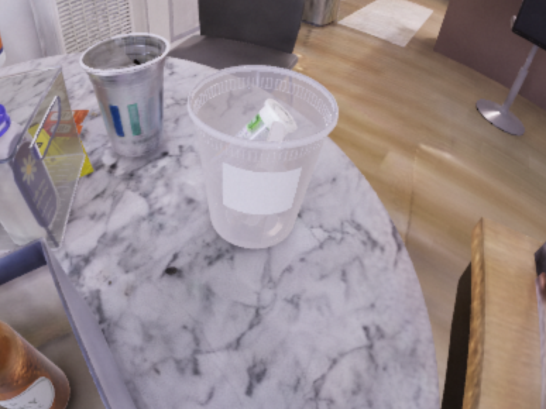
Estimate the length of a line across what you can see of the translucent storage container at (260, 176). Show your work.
Actual size ≈ 15.9 cm
Edges: (213, 226), (279, 67)
Size in pixels = √((279 - 213)² + (226 - 67)²) = 172 px
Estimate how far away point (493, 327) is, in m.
0.26
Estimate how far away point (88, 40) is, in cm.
115.9
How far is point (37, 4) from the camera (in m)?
0.97
